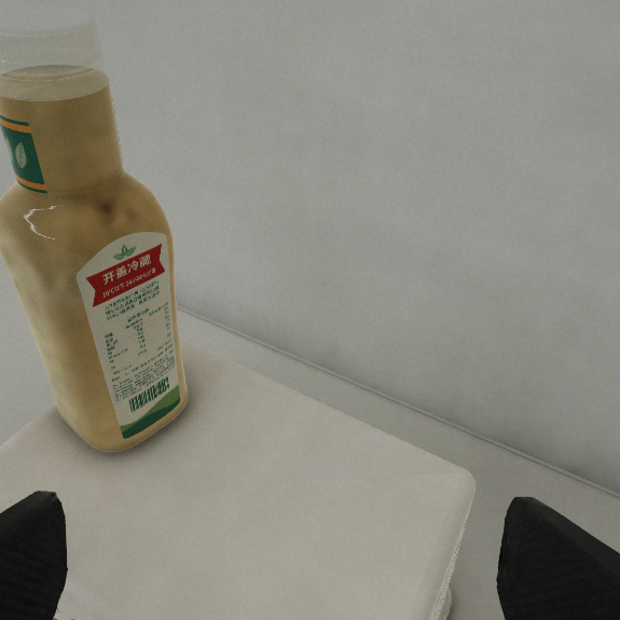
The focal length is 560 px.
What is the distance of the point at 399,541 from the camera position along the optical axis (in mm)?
267

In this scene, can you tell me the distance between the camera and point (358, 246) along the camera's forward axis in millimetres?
446

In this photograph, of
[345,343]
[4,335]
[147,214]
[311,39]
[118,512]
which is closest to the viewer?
[147,214]

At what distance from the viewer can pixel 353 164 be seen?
407mm

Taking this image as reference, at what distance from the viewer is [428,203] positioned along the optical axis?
15.54 inches

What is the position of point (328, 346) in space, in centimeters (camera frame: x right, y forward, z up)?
(1.7, 52.8, -3.5)

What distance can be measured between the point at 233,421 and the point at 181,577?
0.291ft

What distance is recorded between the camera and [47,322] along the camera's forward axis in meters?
0.24

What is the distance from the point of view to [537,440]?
467 mm

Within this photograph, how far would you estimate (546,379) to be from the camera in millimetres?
429

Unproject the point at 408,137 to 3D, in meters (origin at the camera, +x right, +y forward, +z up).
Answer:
(0.067, 0.375, 0.117)

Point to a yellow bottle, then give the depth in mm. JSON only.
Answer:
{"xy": [99, 244], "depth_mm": 222}

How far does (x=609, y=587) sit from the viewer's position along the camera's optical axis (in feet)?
0.26

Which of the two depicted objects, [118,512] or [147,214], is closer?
[147,214]

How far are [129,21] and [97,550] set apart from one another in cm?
38.2

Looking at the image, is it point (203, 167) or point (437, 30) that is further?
point (203, 167)

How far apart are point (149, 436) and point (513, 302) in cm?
26.8

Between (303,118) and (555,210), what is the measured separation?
7.36 inches
